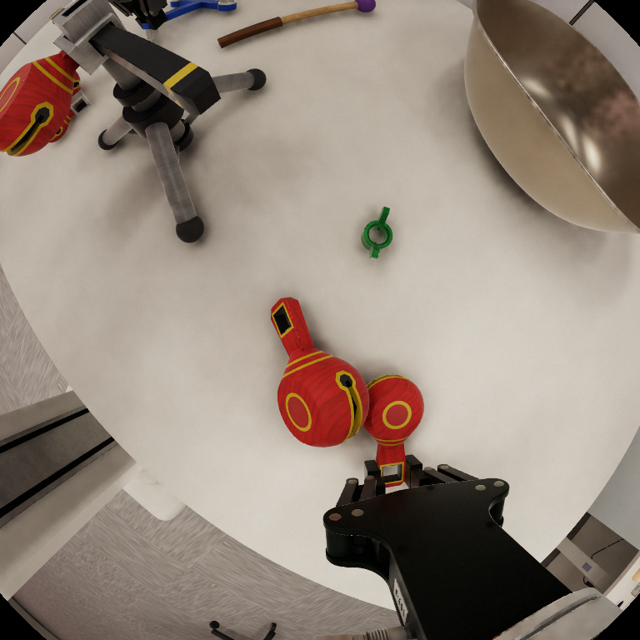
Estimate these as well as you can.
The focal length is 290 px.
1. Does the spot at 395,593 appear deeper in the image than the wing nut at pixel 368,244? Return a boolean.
false
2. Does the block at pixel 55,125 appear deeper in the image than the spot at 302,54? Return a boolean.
false
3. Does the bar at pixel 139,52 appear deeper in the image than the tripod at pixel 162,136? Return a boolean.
false
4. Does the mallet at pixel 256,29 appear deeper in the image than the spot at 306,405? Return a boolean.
true
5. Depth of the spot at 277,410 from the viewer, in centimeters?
I'd say 18.0 cm.
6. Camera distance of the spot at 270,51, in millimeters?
About 172 mm.
